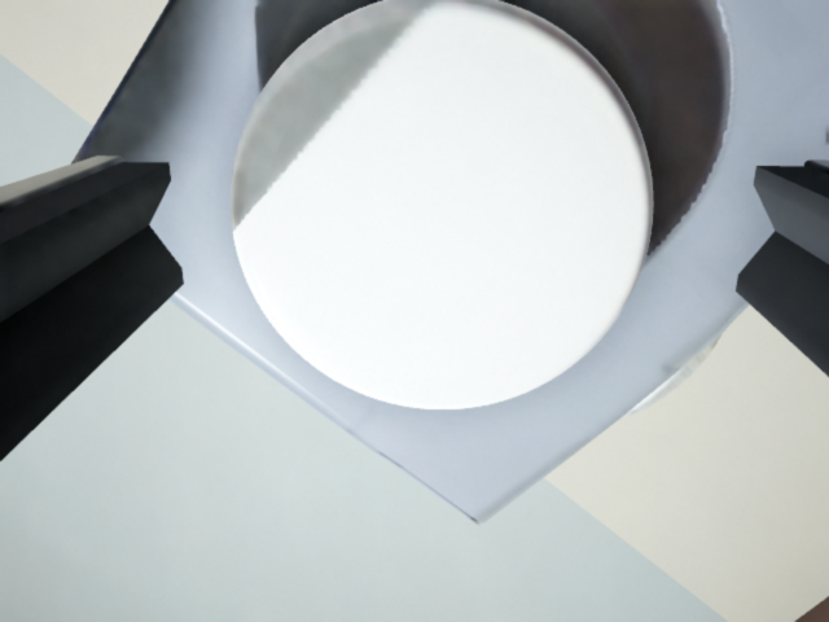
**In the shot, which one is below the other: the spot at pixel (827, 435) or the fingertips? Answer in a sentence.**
In the shot, the spot at pixel (827, 435) is below the fingertips.

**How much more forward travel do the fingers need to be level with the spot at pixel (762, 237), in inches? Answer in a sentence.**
Projected onto the approach axis, the distance from the fingertips to the spot at pixel (762, 237) comes to 0.2 in.

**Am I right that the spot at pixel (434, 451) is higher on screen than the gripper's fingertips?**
No.

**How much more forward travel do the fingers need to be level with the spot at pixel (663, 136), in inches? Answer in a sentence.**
Projected onto the approach axis, the distance from the fingertips to the spot at pixel (663, 136) comes to 0.2 in.

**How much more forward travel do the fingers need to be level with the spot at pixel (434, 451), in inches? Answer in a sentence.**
Projected onto the approach axis, the distance from the fingertips to the spot at pixel (434, 451) comes to 0.3 in.

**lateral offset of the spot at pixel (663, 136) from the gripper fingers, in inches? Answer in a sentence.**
In the left-right direction, the spot at pixel (663, 136) is displaced from the claw by 1.5 in right.

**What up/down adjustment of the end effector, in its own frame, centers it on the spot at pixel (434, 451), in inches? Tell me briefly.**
The gripper should go 2.3 in down.

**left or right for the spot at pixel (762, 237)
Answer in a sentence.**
To reach the spot at pixel (762, 237), the hand has to go right.

